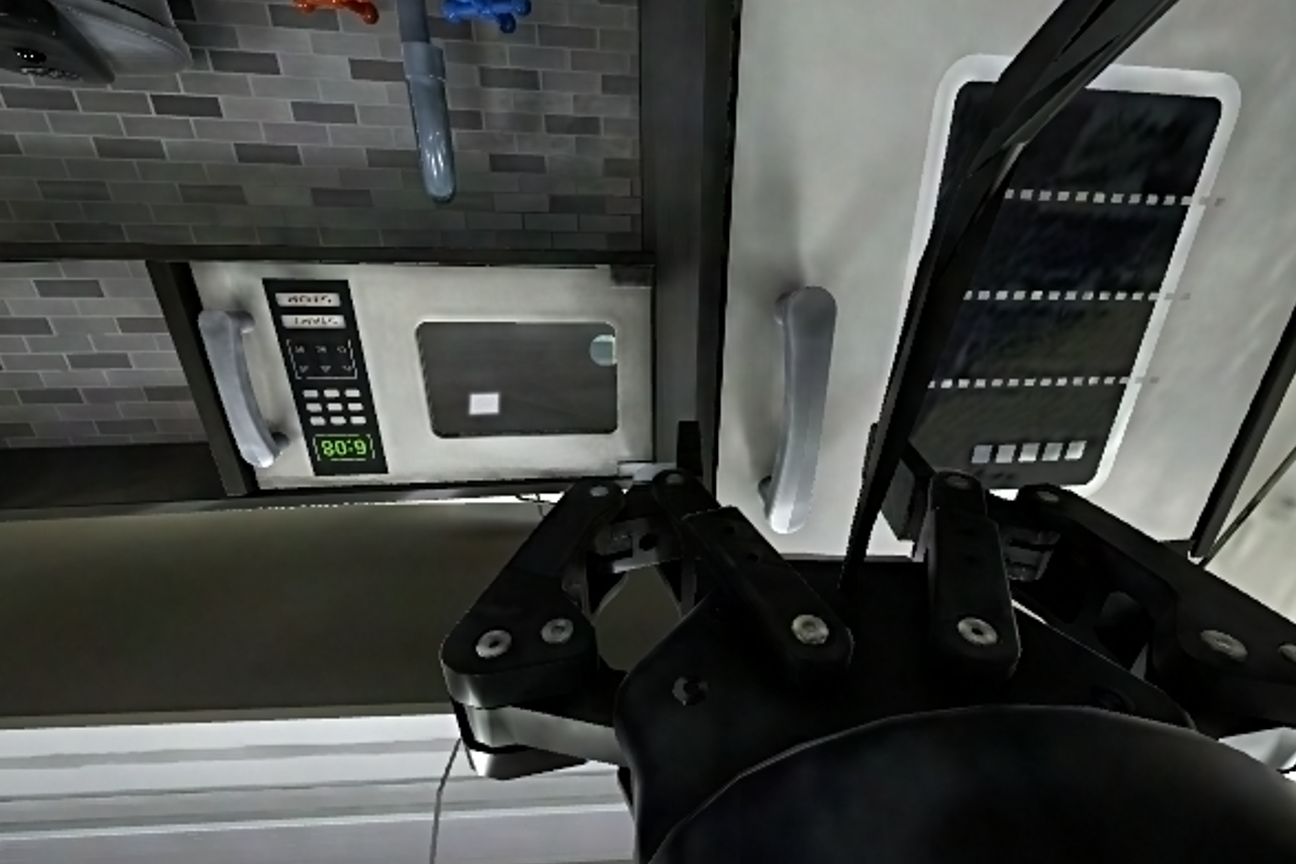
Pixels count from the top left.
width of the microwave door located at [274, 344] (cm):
15.0
